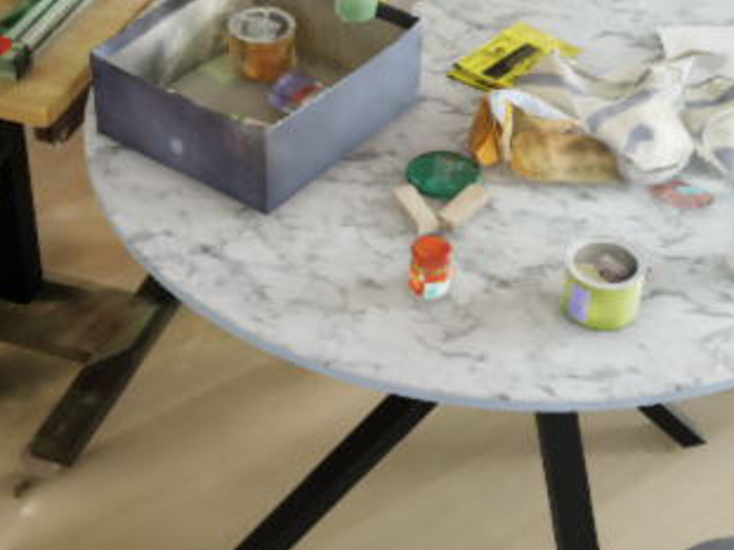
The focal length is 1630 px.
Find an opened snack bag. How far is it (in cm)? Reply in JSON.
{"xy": [513, 128], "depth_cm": 193.0}
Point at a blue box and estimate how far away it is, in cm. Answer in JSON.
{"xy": [178, 64], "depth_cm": 206.0}
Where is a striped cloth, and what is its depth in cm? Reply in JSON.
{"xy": [702, 123], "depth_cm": 194.3}
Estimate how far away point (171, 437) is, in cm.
261.0
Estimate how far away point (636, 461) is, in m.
2.58
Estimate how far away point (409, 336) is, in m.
1.70
